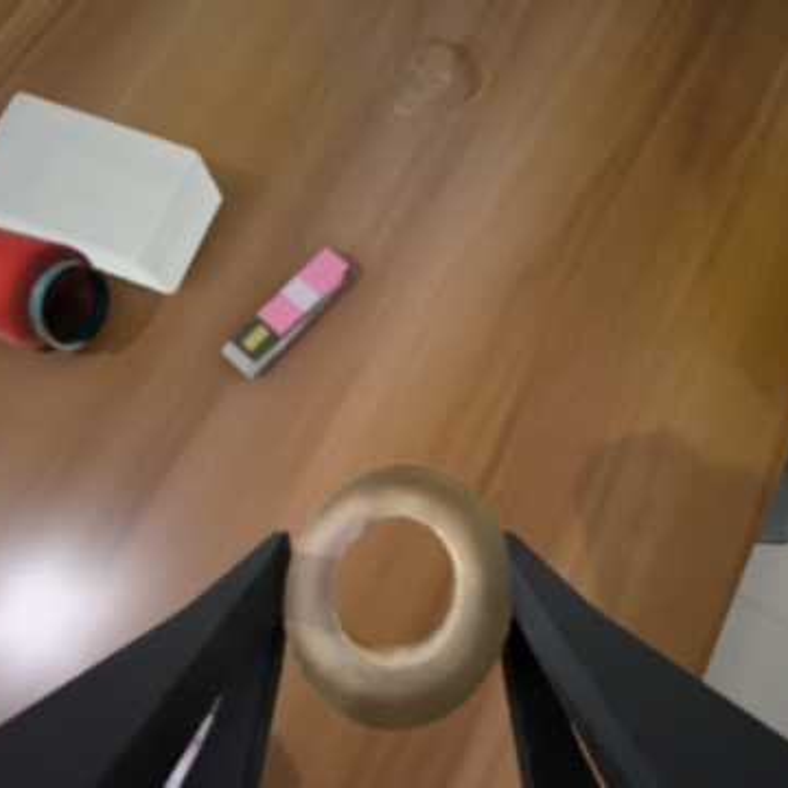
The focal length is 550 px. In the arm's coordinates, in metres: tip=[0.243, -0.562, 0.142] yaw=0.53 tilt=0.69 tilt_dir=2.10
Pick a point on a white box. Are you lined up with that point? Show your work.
White box: pixel (55, 189)
Spot straight below the gripper: (395, 536)
Offset right in the image ≈ -0.158 m
Offset up in the image ≈ 0.154 m
Image right, in the arm's axes = (cos(yaw), sin(yaw)) = (cos(0.53), sin(0.53)) = (0.863, 0.506)
Image up, in the arm's axes = (-sin(yaw), cos(yaw)) = (-0.506, 0.863)
Move = offset right × image right + offset up × image up = -0.158 × (0.863, 0.506) + 0.154 × (-0.506, 0.863) = (-0.214, 0.053) m
Goal = tip + move = (0.243, -0.562) + (-0.214, 0.053) = (0.029, -0.509) m
Distance to move = √((-0.214)² + 0.053²) = 0.220 m
Lined up (within 0.02 m)? 0.220 ≥ 0.02, so no
